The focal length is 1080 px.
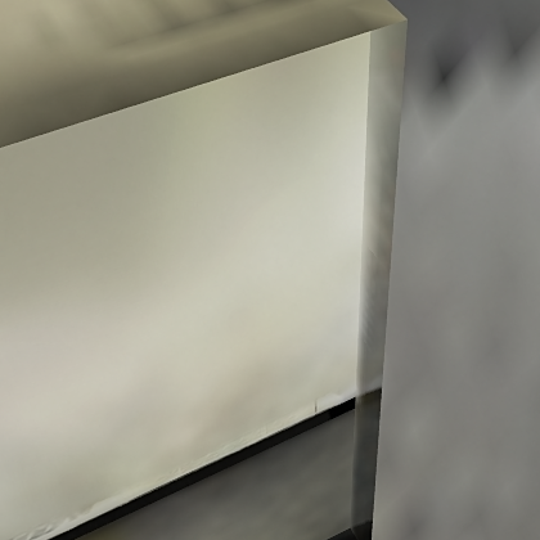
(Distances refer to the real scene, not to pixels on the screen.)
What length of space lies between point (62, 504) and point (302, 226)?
1281 mm

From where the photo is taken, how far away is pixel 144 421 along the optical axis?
11.864 ft

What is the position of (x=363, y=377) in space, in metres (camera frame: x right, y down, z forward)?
(0.345, 0.397, 4.014)

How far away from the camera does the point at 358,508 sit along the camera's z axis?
4.656 metres

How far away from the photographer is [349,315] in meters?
3.802

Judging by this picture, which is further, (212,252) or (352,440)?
(352,440)

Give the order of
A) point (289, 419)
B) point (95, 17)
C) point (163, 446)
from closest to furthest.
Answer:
point (95, 17) → point (163, 446) → point (289, 419)

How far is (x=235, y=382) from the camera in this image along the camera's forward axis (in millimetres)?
3729

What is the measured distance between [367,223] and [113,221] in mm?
896

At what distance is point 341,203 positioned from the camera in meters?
3.389

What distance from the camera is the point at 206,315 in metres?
3.418

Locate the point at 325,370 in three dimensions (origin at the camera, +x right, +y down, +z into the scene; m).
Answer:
(0.204, 0.368, 3.957)

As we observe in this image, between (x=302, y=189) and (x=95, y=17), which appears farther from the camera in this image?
(x=302, y=189)

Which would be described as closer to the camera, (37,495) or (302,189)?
(302,189)

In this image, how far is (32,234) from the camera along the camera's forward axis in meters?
2.850

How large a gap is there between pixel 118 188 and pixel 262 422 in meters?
1.382

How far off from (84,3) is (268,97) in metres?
0.549

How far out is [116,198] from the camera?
2.913 m

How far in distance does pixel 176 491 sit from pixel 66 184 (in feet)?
5.229

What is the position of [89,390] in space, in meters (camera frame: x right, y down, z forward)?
(-0.564, 0.375, 3.373)

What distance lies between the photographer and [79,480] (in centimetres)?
365.0

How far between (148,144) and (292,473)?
75.05 inches

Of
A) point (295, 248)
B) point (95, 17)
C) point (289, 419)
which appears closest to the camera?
point (95, 17)
